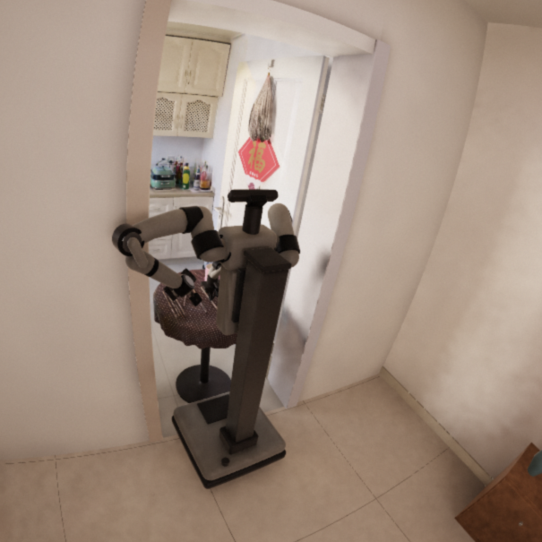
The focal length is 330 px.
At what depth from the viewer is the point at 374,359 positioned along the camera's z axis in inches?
89.42

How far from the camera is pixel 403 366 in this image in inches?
86.90

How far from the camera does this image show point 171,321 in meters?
1.500

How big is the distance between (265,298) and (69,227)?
69.5cm

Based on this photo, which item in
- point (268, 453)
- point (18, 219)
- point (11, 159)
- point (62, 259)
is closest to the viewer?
point (11, 159)

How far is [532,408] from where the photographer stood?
4.284 feet

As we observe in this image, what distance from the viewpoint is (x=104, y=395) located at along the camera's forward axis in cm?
131.1

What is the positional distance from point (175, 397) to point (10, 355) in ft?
3.704

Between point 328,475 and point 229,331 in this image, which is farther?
point 328,475

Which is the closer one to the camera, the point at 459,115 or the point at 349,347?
the point at 459,115

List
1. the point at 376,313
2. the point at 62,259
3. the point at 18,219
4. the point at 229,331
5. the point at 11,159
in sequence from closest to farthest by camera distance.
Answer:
the point at 11,159 < the point at 18,219 < the point at 62,259 < the point at 229,331 < the point at 376,313

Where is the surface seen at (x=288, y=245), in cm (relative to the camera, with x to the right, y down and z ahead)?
(6.0, -9.2, 116.1)

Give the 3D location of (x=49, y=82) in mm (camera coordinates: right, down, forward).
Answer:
(-640, -555, 695)

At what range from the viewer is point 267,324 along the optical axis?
1.113 meters

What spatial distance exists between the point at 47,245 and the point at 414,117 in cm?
163.4

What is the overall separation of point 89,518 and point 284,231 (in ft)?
5.312

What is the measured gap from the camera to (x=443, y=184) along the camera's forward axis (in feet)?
5.565

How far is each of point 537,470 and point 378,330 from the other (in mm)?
1354

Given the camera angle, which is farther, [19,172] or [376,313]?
[376,313]

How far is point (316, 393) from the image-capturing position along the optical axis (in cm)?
211.9

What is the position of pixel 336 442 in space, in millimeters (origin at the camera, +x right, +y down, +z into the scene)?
(404, 1048, 1801)

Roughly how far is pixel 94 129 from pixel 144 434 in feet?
4.997

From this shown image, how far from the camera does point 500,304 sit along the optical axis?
1.530 m
